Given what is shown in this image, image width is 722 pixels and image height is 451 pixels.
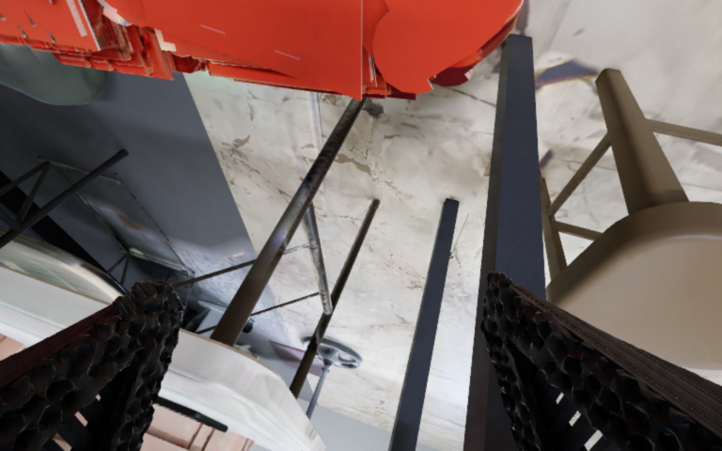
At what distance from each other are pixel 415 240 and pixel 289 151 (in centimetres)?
53.8

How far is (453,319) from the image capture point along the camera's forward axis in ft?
5.021

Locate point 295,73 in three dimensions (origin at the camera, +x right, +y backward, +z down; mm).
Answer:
(-37, -185, -87)

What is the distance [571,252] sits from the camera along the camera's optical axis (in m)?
0.995

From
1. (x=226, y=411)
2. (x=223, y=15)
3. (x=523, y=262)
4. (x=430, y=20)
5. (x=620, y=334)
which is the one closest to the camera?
(x=430, y=20)

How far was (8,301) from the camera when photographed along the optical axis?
0.293 meters

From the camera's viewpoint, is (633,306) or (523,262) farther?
(633,306)

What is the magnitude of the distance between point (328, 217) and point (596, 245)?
0.899 metres

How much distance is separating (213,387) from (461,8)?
0.964 ft

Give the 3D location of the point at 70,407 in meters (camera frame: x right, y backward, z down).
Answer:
(-0.052, -0.058, 0.033)

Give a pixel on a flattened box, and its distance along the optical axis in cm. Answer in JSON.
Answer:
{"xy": [374, 7], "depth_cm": 14.9}

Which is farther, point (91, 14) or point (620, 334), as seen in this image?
point (620, 334)

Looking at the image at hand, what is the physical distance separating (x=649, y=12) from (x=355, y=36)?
67.7cm

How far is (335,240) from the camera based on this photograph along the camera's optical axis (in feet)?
4.363

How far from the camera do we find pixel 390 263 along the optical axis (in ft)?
4.384

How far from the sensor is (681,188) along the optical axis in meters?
0.425

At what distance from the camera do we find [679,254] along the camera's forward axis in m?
0.379

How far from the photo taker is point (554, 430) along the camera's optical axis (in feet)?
0.245
